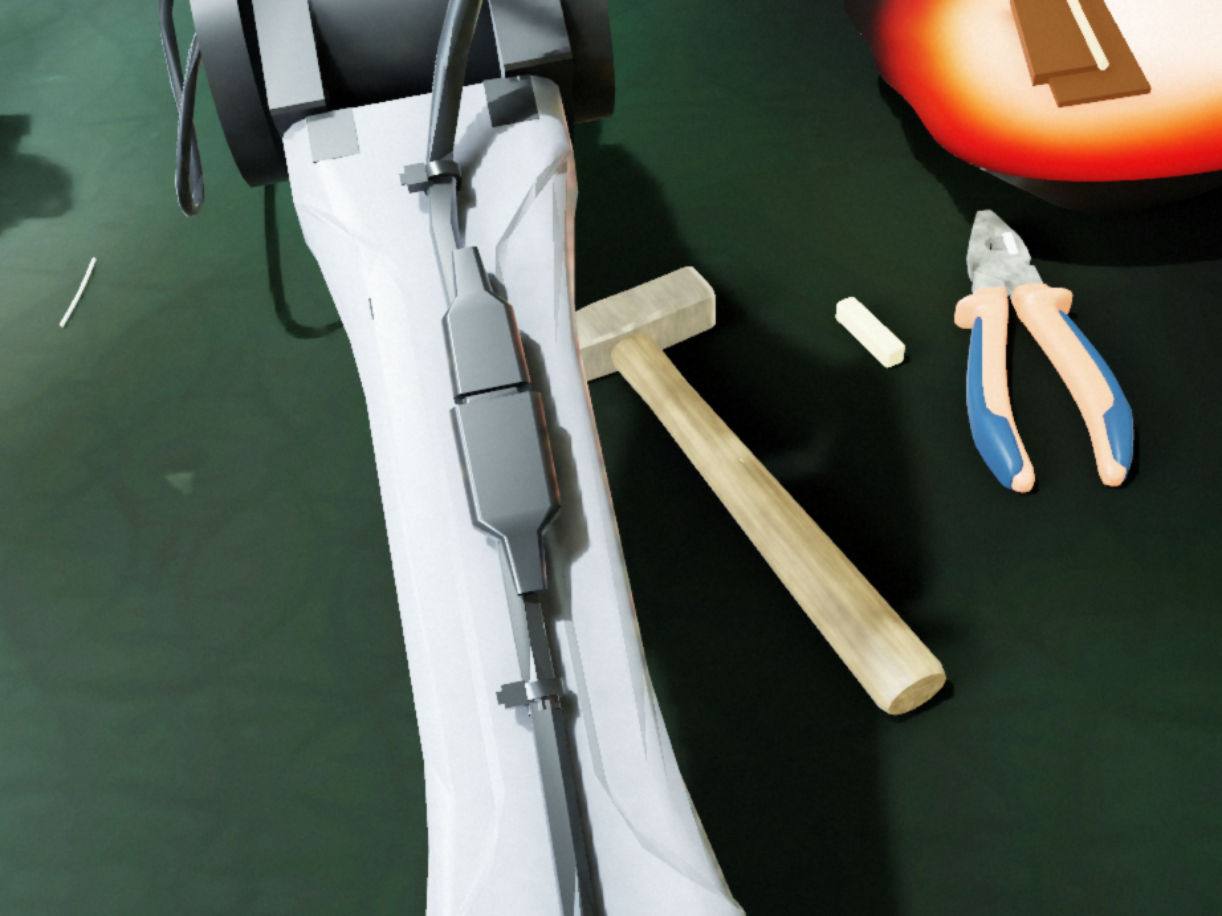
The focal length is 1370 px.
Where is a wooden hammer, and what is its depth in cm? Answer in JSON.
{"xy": [634, 351], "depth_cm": 58.8}
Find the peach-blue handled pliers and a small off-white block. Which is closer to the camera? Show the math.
Peach-blue handled pliers: pixel (1113, 459), depth: about 53.0 cm
Small off-white block: pixel (862, 332), depth: about 59.7 cm
Compare the depths: 53.0 < 59.7
Closer: peach-blue handled pliers
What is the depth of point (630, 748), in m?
0.261
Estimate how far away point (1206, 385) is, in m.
0.566
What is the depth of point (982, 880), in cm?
43.2
